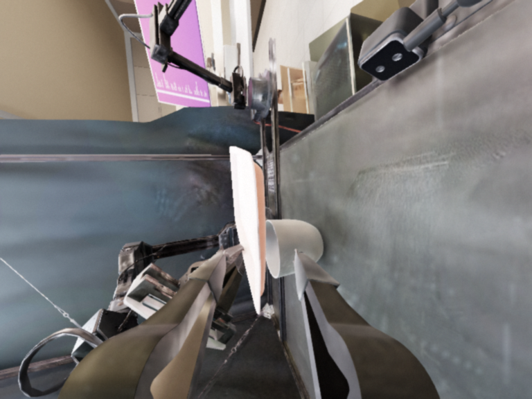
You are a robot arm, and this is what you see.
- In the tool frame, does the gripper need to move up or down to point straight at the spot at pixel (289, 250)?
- Down
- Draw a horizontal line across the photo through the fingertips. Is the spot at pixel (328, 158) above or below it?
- Above
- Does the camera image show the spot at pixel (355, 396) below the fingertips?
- Yes
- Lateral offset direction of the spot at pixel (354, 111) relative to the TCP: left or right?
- Right
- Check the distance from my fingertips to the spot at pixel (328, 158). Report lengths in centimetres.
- 26.7 centimeters
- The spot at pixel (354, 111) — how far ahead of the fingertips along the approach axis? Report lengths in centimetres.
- 18.8 centimeters
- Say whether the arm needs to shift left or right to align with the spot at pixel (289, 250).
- Right
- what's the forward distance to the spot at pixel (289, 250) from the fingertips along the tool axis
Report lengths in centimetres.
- 15.8 centimeters
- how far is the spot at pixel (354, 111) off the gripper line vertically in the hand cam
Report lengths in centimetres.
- Up 12.0 centimeters
